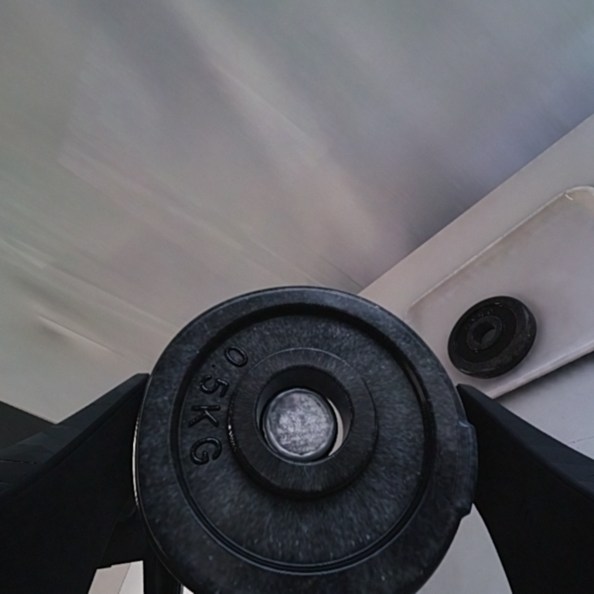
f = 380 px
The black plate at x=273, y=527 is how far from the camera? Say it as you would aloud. Four inches.
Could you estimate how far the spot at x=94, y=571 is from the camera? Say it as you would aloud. Four inches.
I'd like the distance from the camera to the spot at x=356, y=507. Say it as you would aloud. Four inches.
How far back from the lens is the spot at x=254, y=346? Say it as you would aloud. Five inches.
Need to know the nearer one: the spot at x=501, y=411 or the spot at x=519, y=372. The spot at x=501, y=411.
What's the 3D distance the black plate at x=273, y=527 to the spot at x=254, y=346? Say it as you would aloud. Two inches.
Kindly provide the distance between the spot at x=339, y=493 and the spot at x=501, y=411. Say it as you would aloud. Two inches.
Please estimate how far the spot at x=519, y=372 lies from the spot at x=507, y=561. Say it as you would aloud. Twelve inches.
